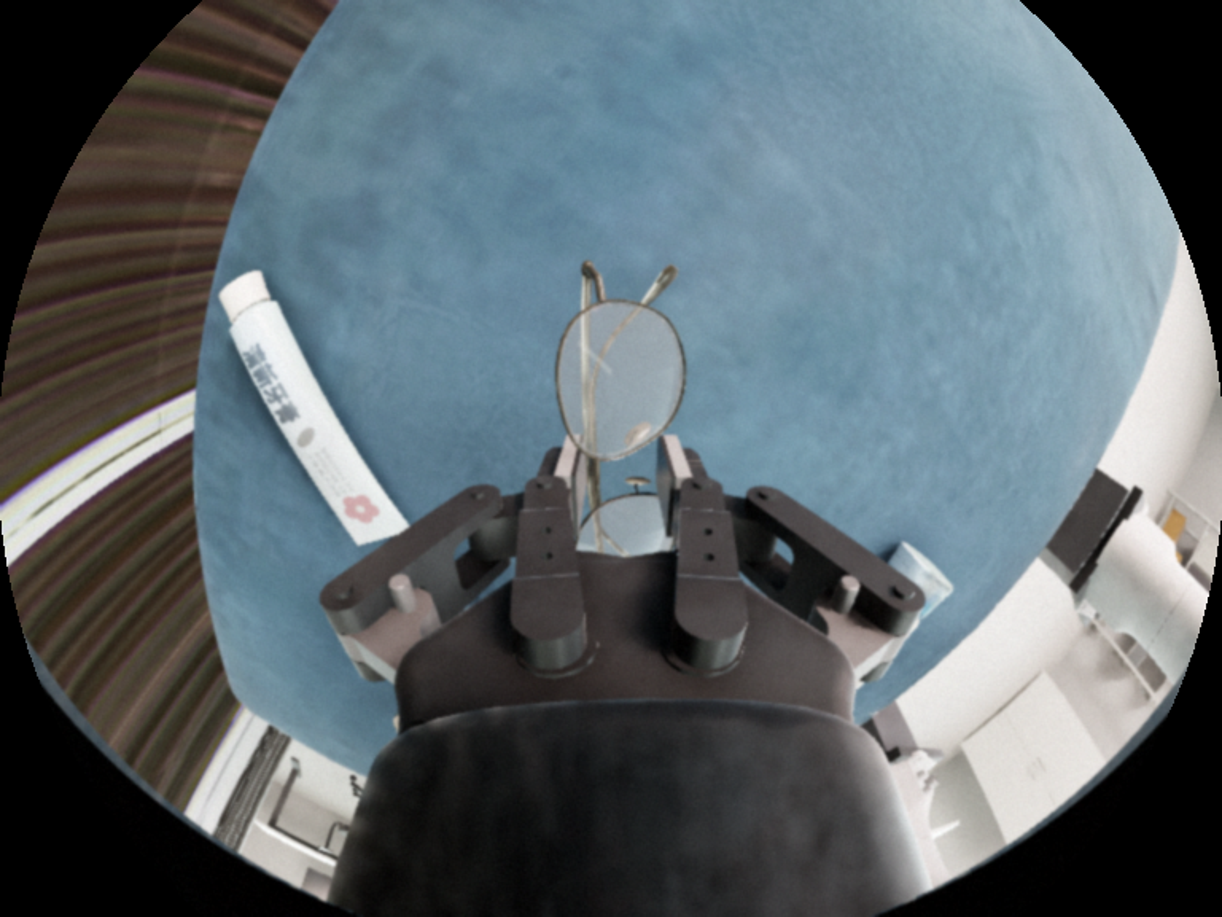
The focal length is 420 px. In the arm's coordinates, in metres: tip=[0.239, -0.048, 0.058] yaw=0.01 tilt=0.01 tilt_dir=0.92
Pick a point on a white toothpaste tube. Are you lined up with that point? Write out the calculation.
White toothpaste tube: pixel (341, 460)
Spot straight below the gripper: (619, 413)
Gap right in the picture: about -0.160 m
Gap up in the picture: about -0.021 m
Picture right, in the arm's axes = (cos(yaw), sin(yaw)) = (cos(0.01), sin(0.01)) = (1.000, 0.010)
Picture up, in the arm's axes = (-sin(yaw), cos(yaw)) = (-0.010, 1.000)
Move = gap right * picture right + gap up * picture up = -0.160 * (1.000, 0.010) + (-0.021) * (-0.010, 1.000) = (-0.160, -0.023) m
Target = tip + move = (0.239, -0.048) + (-0.160, -0.023) = (0.079, -0.071) m
Length of the move = sqrt((-0.160)^2 + (-0.023)^2) = 0.162 m
Lined up (within 0.02 m)? 0.162 >= 0.02, so no
